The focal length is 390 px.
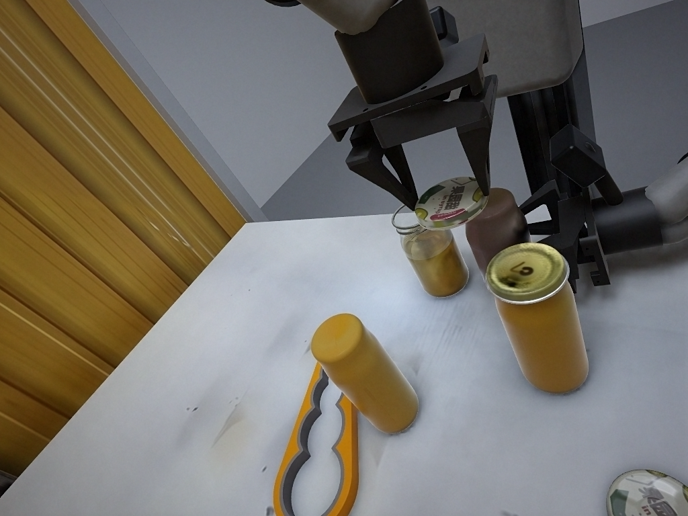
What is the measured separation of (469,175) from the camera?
79.28 inches

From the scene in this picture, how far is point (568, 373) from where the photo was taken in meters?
0.33

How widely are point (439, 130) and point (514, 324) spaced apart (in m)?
0.16

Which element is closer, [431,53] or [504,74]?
[431,53]

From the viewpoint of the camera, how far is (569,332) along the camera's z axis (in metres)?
0.30

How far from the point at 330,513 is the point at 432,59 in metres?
0.38

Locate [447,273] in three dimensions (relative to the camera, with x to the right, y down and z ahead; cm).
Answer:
(12.5, 1.9, 46.9)

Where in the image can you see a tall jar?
(347,351)

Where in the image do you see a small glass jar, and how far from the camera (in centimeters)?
[432,254], 44.9 centimeters

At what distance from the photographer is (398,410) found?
14.77 inches

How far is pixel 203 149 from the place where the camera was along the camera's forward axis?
3.105 ft

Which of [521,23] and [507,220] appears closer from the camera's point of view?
[507,220]

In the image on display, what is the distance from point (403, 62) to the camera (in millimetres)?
226

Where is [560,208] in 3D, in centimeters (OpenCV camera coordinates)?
(21.4, -4.9, 38.3)

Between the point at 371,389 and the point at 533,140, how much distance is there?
57.7cm

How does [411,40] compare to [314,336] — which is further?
[314,336]

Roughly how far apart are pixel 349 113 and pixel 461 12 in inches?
13.40

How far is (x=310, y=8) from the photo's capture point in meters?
0.22

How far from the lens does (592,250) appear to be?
1.133ft
